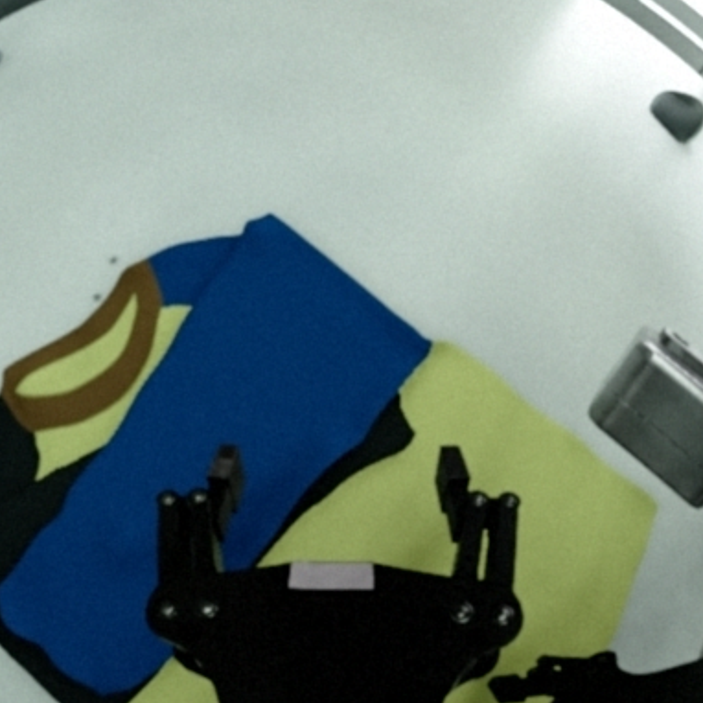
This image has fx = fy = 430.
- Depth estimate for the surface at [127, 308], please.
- 256 millimetres.
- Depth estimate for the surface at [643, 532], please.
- 257 millimetres.
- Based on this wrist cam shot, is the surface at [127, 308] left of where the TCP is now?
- Yes
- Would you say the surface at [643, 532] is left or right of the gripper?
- Going by the photo, right.
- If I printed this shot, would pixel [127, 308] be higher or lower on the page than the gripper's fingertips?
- Pixel [127, 308] is higher in the shot.
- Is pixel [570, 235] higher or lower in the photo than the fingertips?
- In the photo, pixel [570, 235] appears higher than the fingertips.
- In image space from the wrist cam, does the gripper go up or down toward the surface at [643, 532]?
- Down, in the image.
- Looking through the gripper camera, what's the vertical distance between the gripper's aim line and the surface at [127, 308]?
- Offset is 10 millimetres up.
